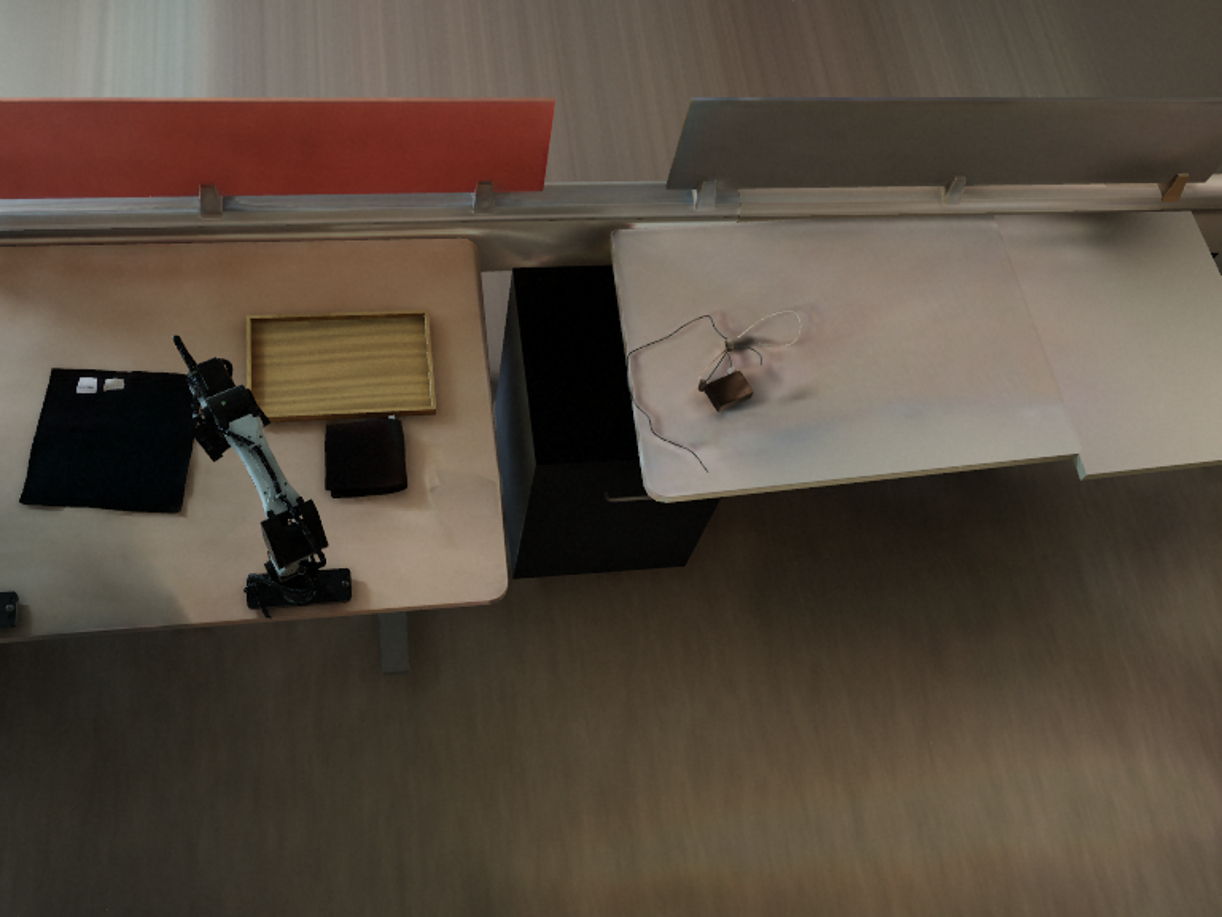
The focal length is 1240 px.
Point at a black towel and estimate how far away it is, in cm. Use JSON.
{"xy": [99, 460], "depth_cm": 250.5}
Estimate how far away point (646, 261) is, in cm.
291.5
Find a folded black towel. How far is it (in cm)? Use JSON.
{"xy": [382, 446], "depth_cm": 258.4}
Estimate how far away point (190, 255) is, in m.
2.748
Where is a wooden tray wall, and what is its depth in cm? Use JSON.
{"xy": [395, 411], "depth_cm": 263.0}
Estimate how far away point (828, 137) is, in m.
2.836
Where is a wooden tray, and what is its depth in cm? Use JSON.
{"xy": [330, 370], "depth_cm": 266.6}
